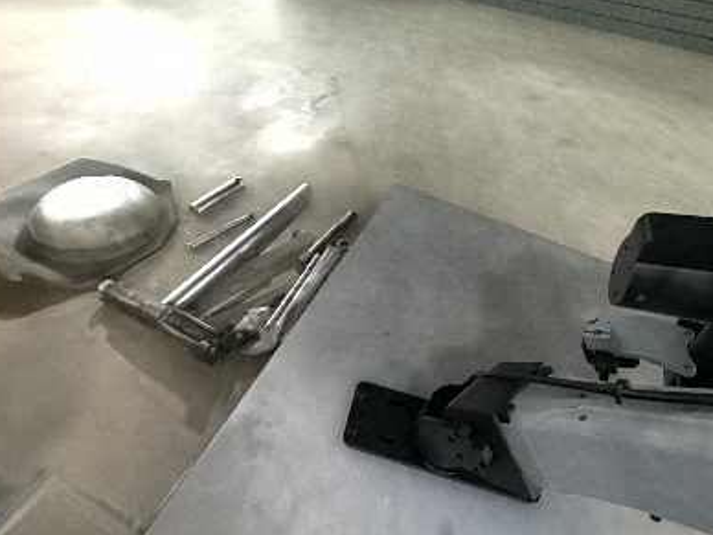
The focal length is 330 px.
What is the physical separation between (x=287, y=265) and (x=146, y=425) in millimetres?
271

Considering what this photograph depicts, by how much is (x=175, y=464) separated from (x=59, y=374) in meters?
0.180

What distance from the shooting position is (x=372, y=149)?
2.698ft

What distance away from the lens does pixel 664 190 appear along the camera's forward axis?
847mm

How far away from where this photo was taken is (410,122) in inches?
38.05

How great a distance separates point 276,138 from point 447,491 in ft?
2.560

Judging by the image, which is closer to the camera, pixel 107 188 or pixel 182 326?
pixel 182 326

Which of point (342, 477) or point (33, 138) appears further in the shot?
point (33, 138)

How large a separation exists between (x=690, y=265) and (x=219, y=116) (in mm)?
943

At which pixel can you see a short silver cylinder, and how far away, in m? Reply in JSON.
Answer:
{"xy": [201, 206], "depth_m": 0.564}

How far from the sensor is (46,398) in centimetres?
35.2

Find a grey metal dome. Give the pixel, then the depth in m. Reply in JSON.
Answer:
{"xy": [74, 204], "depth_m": 0.476}

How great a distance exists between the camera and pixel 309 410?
356mm

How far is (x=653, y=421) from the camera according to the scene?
14.9 centimetres

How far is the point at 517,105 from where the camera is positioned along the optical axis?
3.849 feet

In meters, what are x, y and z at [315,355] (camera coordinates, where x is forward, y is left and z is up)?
(0.402, 0.051, -0.110)

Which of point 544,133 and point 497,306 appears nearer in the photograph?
point 497,306

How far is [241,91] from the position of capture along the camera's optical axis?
0.986 metres

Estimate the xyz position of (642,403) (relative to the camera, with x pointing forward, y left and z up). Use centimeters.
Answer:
(16.0, -14.4, -6.9)
